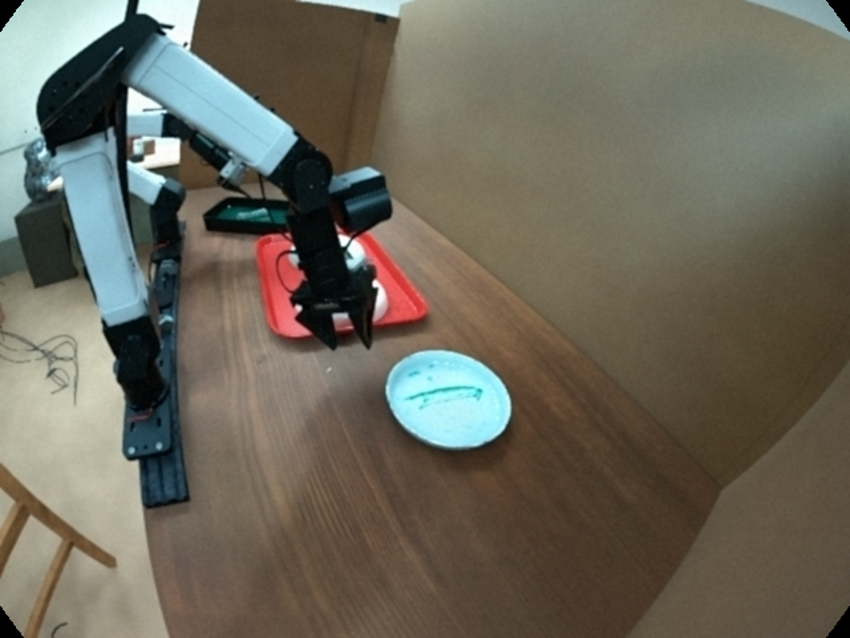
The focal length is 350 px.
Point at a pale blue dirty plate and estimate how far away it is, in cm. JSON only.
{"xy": [446, 411], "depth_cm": 49.9}
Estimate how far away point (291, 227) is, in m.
0.376
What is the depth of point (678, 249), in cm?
48.7
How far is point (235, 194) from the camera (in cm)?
107.2
